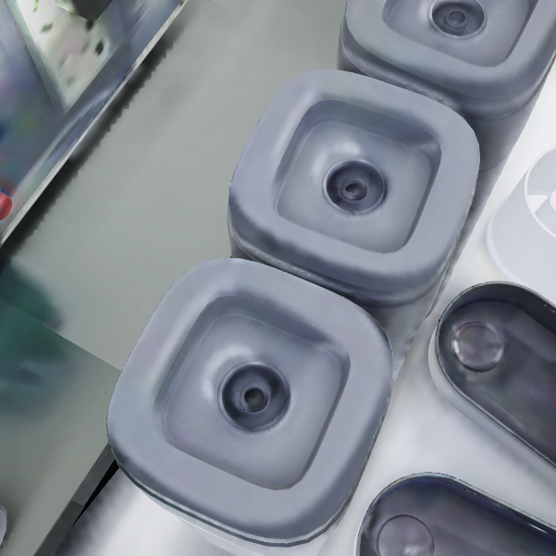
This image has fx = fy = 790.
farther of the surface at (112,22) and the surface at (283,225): The surface at (112,22).
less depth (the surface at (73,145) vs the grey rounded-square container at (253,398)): The grey rounded-square container at (253,398).
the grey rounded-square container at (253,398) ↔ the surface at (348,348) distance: 3.5 cm.
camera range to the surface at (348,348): 24.0 cm.
